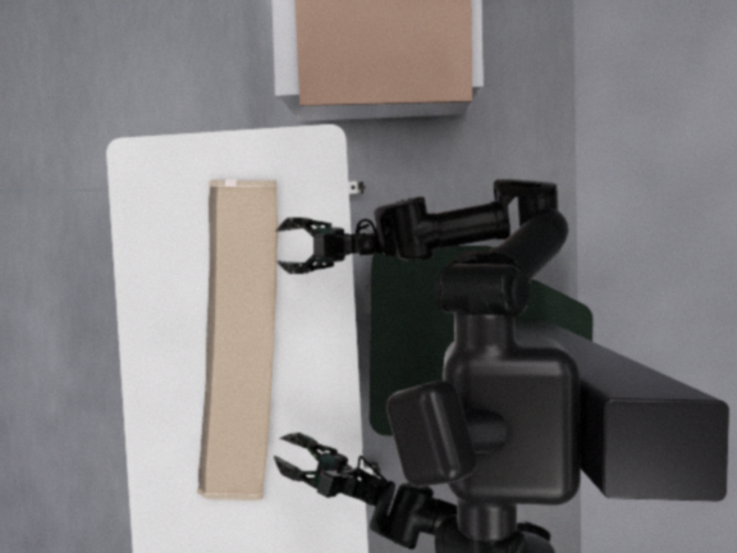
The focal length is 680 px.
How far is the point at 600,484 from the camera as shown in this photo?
1031 millimetres

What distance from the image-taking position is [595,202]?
95.73 inches

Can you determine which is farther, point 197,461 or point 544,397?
point 197,461

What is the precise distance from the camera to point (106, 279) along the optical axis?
2.508m

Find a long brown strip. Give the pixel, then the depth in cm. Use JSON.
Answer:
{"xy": [233, 309], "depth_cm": 168.6}

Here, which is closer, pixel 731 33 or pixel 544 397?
pixel 544 397

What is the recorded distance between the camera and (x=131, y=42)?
8.085ft

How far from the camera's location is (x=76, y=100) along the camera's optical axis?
2481 mm

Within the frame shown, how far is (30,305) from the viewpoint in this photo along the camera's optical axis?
252.3cm

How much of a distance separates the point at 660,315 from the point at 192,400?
1652 millimetres

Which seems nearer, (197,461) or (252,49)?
(197,461)

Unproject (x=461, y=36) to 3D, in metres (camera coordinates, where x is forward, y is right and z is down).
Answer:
(1.962, 0.264, -0.685)

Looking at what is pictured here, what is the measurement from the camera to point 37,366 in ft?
8.308

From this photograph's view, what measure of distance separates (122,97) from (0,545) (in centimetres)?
176.0

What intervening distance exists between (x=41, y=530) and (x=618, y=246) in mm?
2381

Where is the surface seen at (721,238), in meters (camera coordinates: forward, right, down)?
(2.422, 1.225, -0.131)

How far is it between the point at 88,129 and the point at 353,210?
1.022 m

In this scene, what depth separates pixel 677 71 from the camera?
2401 millimetres
